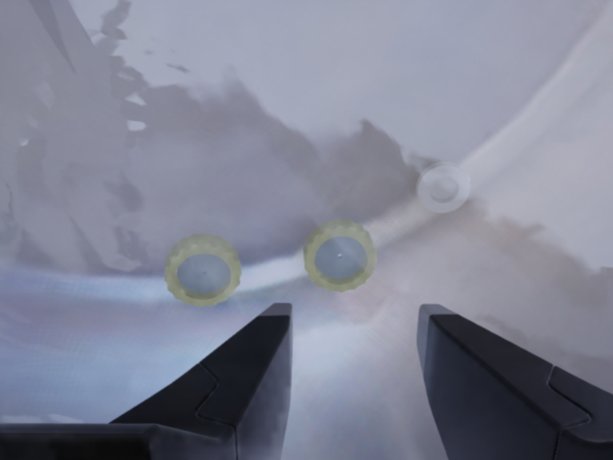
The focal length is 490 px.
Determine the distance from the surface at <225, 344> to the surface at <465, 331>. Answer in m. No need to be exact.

Just about 0.04 metres.

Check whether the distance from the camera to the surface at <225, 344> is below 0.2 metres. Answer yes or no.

yes

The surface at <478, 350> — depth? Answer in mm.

Roughly 79 millimetres from the viewpoint.

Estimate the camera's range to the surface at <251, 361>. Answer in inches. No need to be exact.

About 3 inches from the camera.

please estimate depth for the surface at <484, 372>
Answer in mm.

It's about 74 millimetres away.

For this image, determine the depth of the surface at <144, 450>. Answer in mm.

It's about 34 millimetres away.

